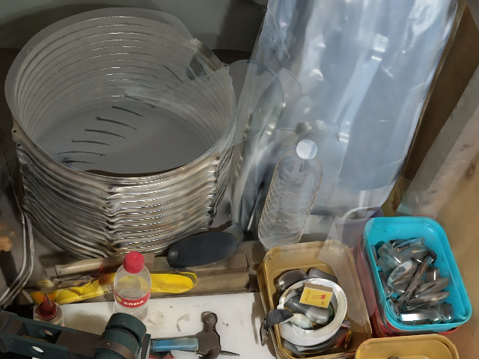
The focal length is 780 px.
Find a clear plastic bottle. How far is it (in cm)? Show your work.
Location: (290, 210)
Endpoints: (268, 194), (311, 209)
Size in pixels = sqrt((311 - 268)^2 + (209 - 194)^2) = 46 px
Physical size ≈ 7.5 cm
Distance = focal length * physical size / size in pixels = 780 * 7.5 / 46 = 127.2 cm
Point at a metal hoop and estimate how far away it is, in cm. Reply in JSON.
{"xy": [168, 209], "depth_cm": 124.9}
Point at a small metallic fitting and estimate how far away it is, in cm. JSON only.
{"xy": [432, 274], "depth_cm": 130.0}
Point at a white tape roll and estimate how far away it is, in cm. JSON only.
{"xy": [294, 336], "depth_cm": 123.3}
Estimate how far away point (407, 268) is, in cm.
128.2
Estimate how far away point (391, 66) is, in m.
1.18
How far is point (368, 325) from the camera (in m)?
1.24
